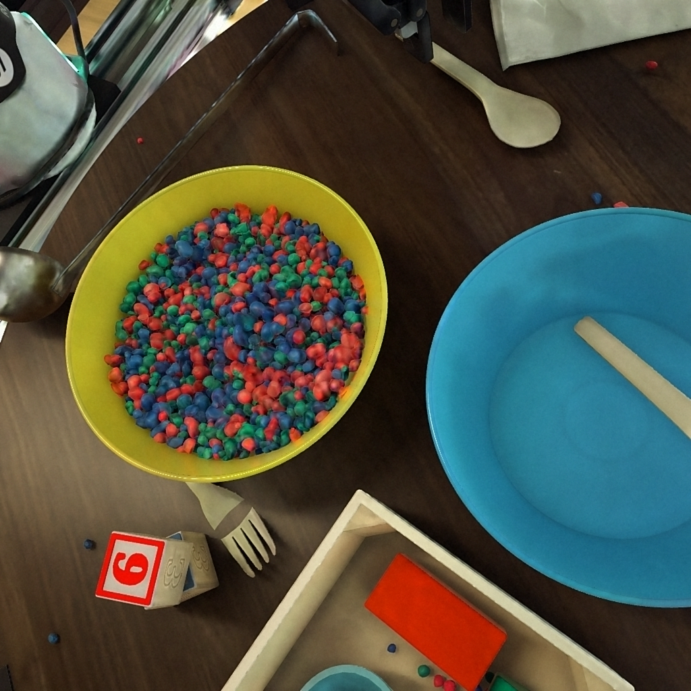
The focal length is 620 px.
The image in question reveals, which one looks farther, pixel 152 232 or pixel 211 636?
pixel 152 232

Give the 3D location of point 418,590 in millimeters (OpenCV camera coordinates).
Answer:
(34, 113, 286)

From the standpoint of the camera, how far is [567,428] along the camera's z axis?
0.326 meters

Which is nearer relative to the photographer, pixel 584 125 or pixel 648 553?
pixel 648 553

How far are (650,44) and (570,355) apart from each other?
0.219m

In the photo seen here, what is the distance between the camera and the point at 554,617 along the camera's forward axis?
30.3cm

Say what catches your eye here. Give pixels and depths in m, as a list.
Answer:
- wooden spoon (534, 118): 0.392 m
- yellow bowl (143, 234): 0.362 m
- red block (445, 617): 0.281 m
- metal ladle (40, 295): 0.383 m

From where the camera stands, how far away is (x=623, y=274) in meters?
0.319

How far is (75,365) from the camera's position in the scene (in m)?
0.330

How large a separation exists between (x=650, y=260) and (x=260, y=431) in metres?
0.214

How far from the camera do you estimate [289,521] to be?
0.345 meters

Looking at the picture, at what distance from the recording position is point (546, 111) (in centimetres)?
38.9

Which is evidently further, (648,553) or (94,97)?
(94,97)

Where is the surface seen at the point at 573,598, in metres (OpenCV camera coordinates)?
(0.112, 0.123, 0.304)

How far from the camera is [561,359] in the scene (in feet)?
1.111

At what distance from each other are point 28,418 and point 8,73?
1.060 ft

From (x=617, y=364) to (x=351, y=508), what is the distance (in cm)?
15.2

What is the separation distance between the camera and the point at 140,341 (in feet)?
1.164
